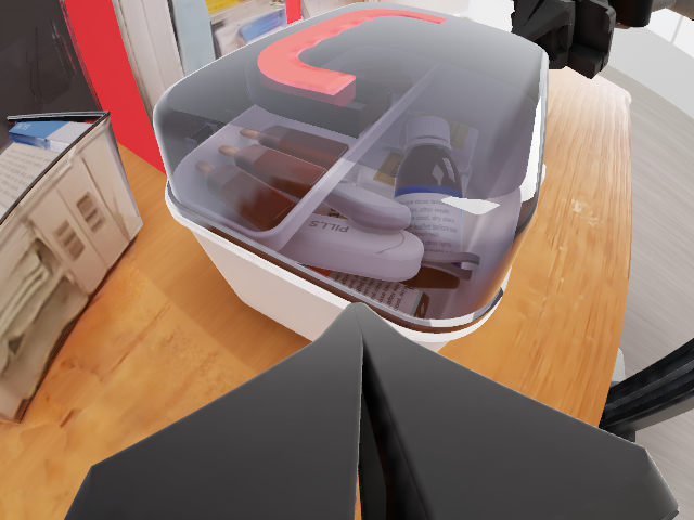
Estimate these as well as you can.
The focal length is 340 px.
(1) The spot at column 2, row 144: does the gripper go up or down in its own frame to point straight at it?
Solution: up
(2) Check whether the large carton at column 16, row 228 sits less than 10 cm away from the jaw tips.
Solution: No
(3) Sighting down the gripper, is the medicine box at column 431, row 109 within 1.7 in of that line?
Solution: No
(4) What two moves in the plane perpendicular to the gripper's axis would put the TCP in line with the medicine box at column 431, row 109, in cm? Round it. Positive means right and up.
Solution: 2, 6
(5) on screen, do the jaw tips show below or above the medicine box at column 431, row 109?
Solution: Below
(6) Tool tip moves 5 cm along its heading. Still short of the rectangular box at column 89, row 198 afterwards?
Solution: Yes
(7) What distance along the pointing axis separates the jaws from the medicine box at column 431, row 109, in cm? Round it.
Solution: 3
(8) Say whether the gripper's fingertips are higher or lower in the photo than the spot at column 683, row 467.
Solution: Higher
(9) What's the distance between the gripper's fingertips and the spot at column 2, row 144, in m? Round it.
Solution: 0.41
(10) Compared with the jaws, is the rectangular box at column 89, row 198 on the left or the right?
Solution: left
